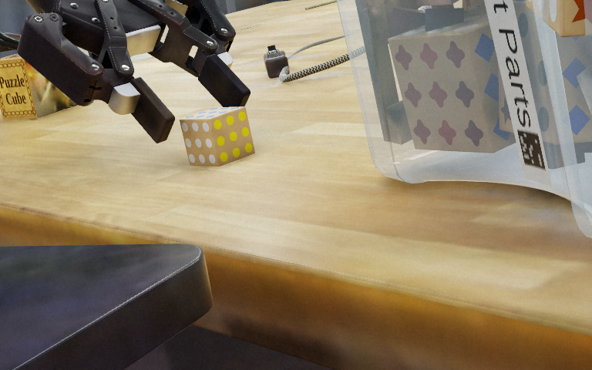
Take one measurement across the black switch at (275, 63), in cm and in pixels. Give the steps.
True size ≈ 2.1 cm
Edges: (265, 66), (288, 60)
Apparent size = √((288 - 265)² + (66 - 60)²) = 24 px
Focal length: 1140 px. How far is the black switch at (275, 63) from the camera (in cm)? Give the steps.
Depth = focal length · true size / apparent size = 1140 · 2.1 / 24 = 99.8 cm
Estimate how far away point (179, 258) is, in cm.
38.1
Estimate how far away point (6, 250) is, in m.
0.44
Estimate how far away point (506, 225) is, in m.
0.46
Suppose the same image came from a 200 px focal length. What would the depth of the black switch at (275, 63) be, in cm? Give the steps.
Depth = focal length · true size / apparent size = 200 · 2.1 / 24 = 17.5 cm
